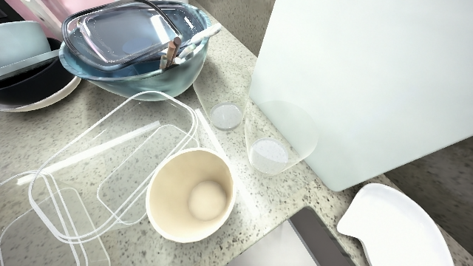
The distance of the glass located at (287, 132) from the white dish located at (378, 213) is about 6.8 inches.
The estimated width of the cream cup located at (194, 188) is 3.5 inches.
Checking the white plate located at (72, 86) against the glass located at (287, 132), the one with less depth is the glass.
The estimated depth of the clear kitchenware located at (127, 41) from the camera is 10.8 inches.
